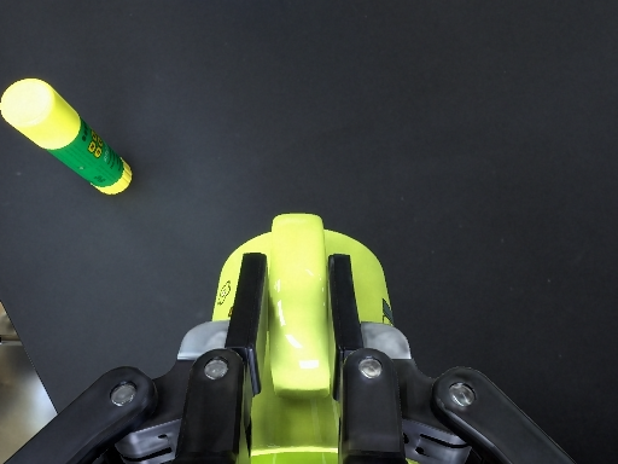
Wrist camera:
[request] Point 85,375 and point 560,108: which one is nearer to the camera?
[reply] point 85,375
[request] Relative to the camera, is point 86,289 nearer than point 1,343?
[reply] yes
[request] Point 191,155 from point 560,108, distance?
[reply] approximately 316 millimetres
[request] How far would I have to move to get from point 421,54 to point 85,375 in a straight line?
[reply] approximately 376 millimetres
[request] Find the distance between point 191,155 and the camera.
[reply] approximately 358 millimetres
[request] Tell me how far into the scene point 120,21 sits, measured from the camera.
[reply] approximately 390 millimetres
[request] Depth of point 421,54 from the viewer?
[reply] approximately 383 millimetres
[request] Based on this photo, what's the distance between point 1,343 and point 120,21?
[reply] approximately 333 millimetres
